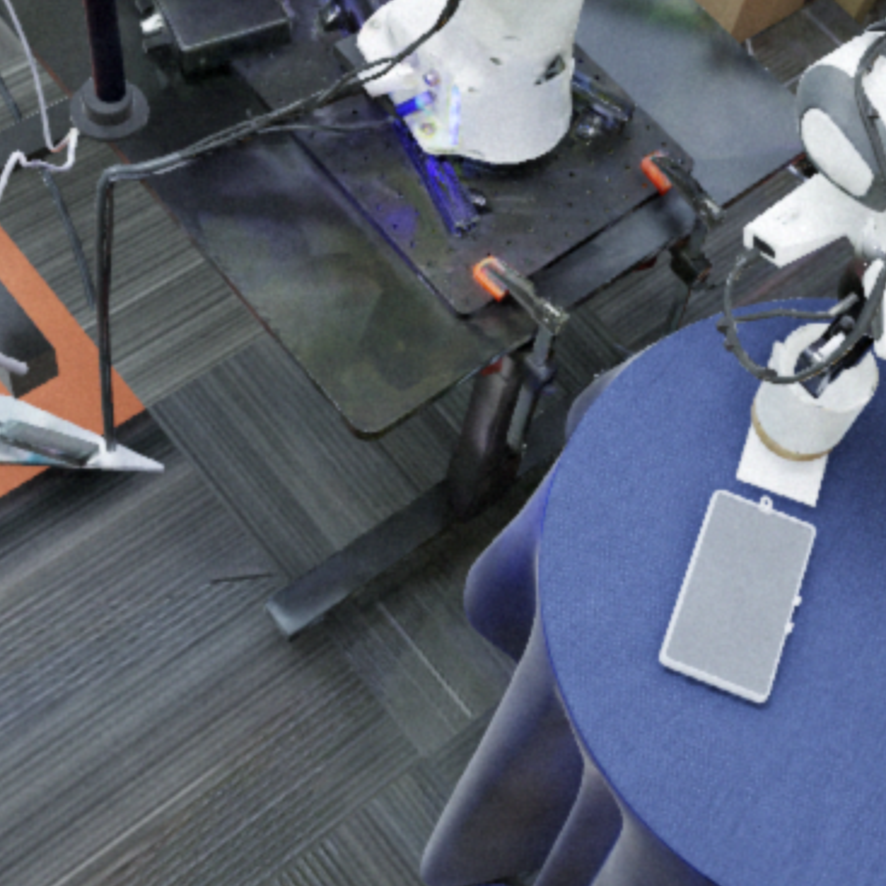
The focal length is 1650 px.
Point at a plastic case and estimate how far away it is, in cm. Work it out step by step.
Pixel: (768, 561)
Endpoints: (685, 574), (793, 610)
Span in pixels = sqrt((793 - 685)^2 + (610 - 574)^2) = 114 px
Real span: about 9.7 cm
Depth = focal length * real span / span in pixels = 1650 * 9.7 / 114 = 140.4 cm
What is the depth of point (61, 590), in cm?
209.3
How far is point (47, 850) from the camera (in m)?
1.935
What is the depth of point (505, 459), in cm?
205.7
